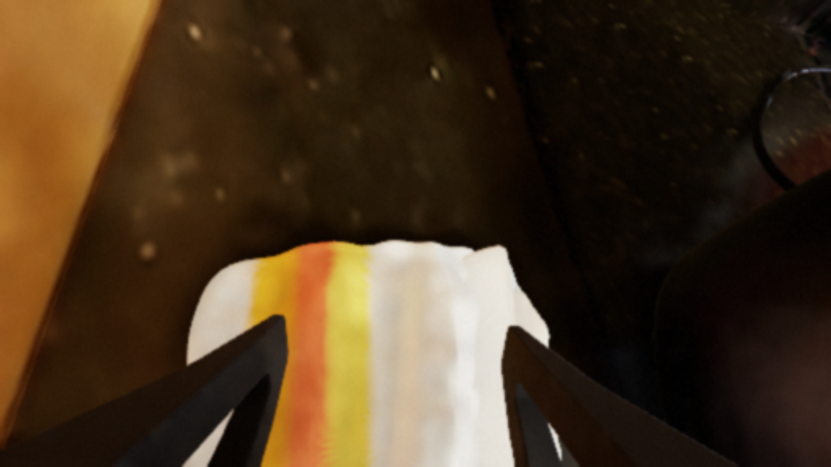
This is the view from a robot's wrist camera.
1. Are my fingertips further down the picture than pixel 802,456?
No.
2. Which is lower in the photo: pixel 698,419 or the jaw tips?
Pixel 698,419.
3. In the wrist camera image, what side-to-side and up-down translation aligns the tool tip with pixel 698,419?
Right by 114 mm; down by 62 mm.
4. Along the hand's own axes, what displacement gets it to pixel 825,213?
Right by 141 mm; up by 18 mm; forward by 41 mm.
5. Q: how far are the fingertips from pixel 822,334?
128 mm.
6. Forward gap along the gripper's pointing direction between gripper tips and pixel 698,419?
26 mm.
